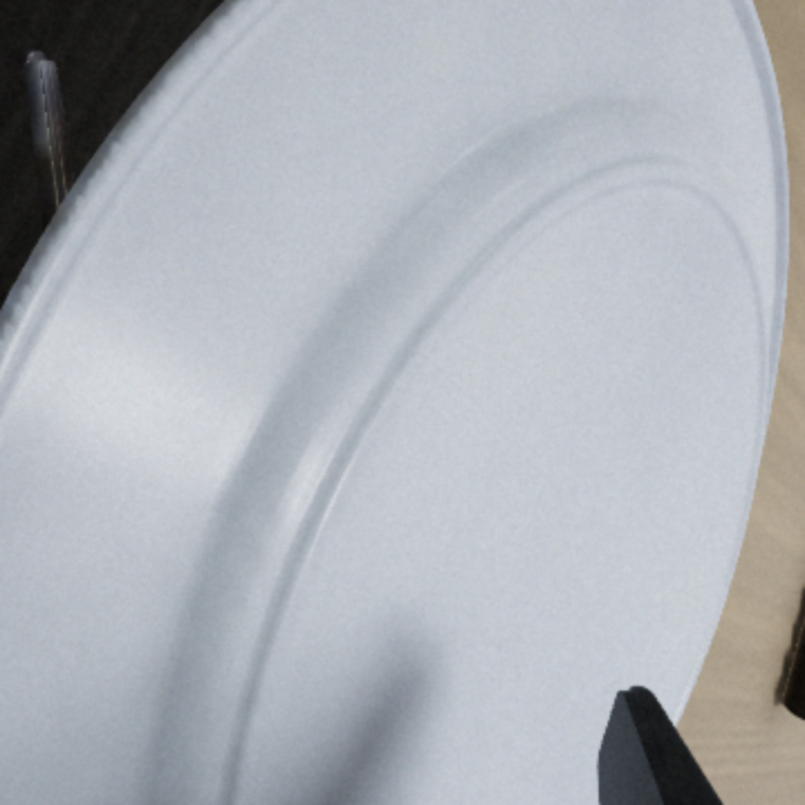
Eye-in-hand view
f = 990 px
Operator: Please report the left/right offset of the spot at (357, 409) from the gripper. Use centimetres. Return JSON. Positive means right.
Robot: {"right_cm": 1.1}
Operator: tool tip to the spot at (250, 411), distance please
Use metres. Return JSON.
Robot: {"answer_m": 0.033}
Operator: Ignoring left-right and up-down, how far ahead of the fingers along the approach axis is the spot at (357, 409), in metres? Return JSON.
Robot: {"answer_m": 0.011}
